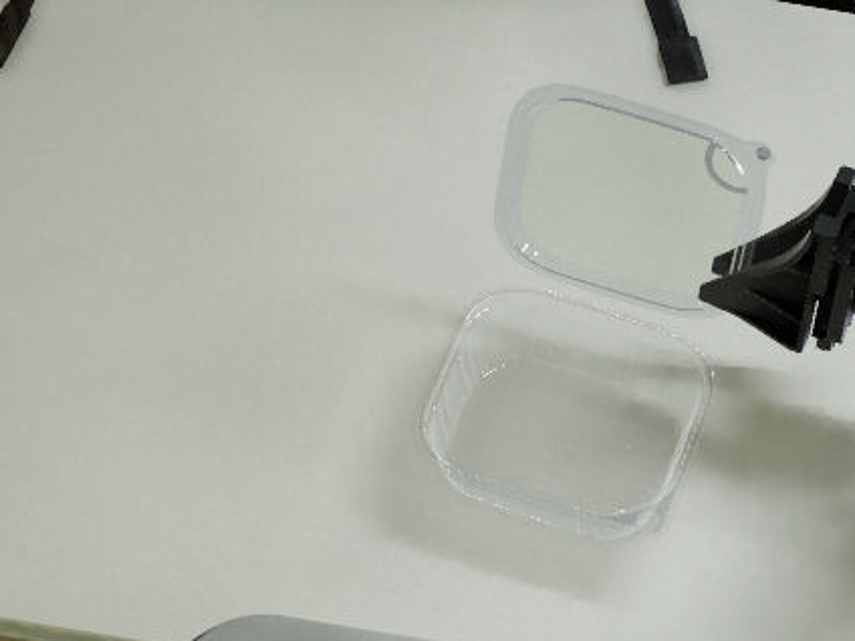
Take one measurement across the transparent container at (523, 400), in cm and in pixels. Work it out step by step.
Actual size ≈ 18.4 cm
Opposite edges: (433, 368), (697, 456)
Size in pixels = √((697 - 433)² + (456 - 368)²) = 278 px
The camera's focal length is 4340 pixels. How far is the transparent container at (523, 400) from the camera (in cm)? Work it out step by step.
Distance from the camera = focal length × actual size / size in pixels = 4340 × 18.4 / 278 = 287.3 cm
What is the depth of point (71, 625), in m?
2.819
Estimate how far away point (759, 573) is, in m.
2.882
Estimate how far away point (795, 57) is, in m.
3.087
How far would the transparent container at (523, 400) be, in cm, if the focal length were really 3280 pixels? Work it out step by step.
Distance from the camera = focal length × actual size / size in pixels = 3280 × 18.4 / 278 = 217.1 cm
